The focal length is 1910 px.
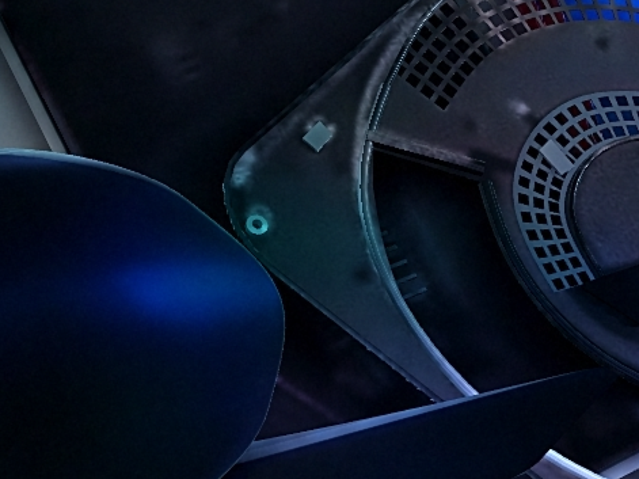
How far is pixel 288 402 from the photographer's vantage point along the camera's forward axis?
12.39 inches

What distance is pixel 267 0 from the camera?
0.344 metres

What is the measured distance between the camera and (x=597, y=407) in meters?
0.318

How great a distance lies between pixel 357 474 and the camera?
0.499 feet

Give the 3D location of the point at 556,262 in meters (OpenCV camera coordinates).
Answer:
(0.040, 0.004, 0.327)

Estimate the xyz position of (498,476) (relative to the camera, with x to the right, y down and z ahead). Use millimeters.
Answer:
(14, 18, 148)

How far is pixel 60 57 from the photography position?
1.104ft

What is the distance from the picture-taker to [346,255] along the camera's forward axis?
310mm

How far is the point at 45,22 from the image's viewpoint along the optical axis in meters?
0.339

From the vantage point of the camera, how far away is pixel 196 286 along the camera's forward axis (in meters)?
0.151

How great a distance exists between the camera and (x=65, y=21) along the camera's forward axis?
339 millimetres
